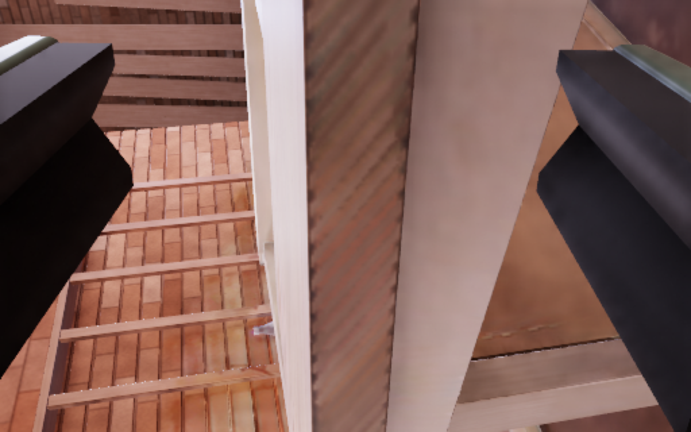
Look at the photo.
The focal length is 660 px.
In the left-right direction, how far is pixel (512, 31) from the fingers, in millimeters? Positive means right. 38
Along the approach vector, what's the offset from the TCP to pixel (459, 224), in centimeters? 7.0
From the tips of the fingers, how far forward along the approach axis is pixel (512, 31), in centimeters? 5.2
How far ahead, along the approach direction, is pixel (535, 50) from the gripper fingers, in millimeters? 55
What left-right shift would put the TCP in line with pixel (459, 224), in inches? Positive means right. 1.3
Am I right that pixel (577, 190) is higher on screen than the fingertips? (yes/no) no
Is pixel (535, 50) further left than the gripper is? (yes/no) no
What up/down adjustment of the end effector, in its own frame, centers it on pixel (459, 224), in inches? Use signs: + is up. -2.3
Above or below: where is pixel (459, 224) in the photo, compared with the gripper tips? below
